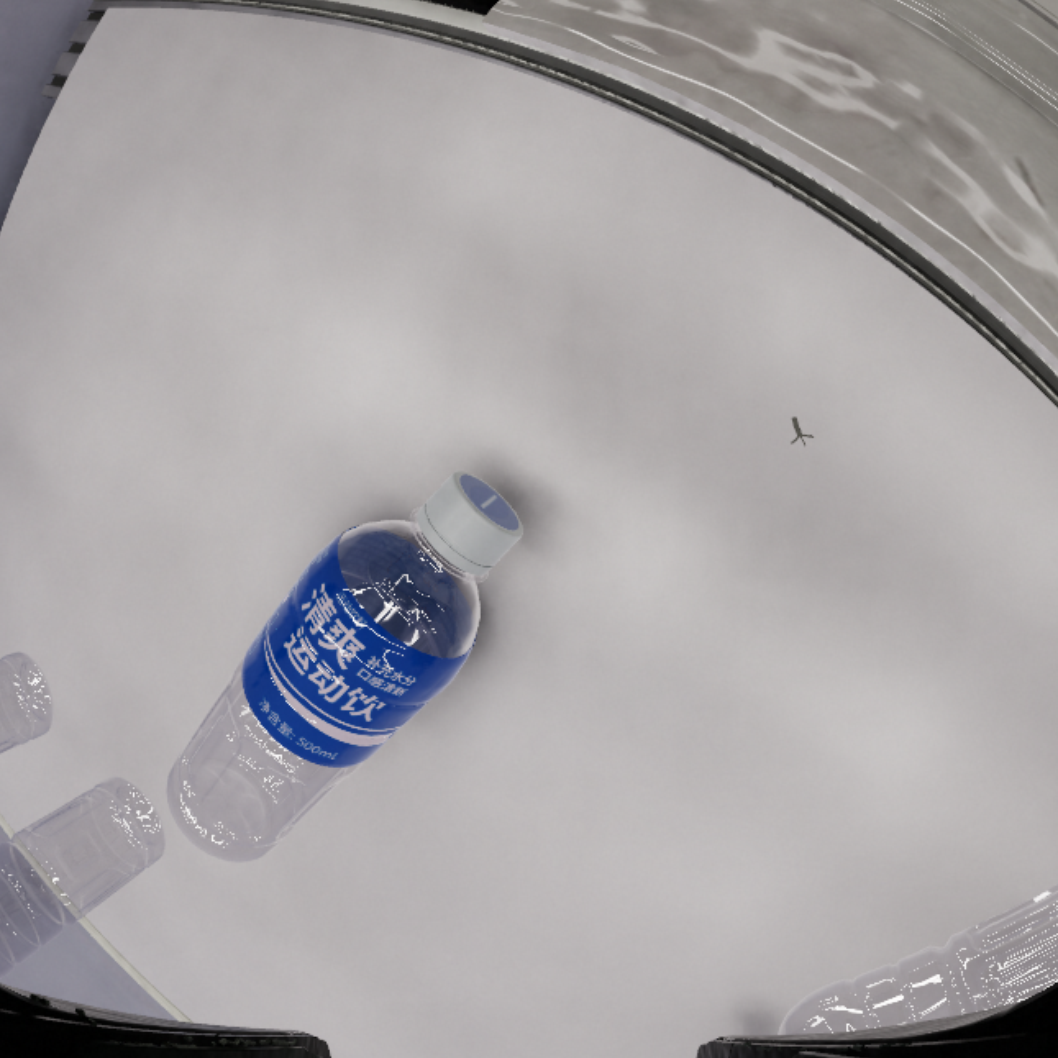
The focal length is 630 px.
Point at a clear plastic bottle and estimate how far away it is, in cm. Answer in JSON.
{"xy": [302, 712], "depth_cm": 20.5}
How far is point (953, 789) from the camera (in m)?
0.210
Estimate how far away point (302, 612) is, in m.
0.197
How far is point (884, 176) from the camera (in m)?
0.152
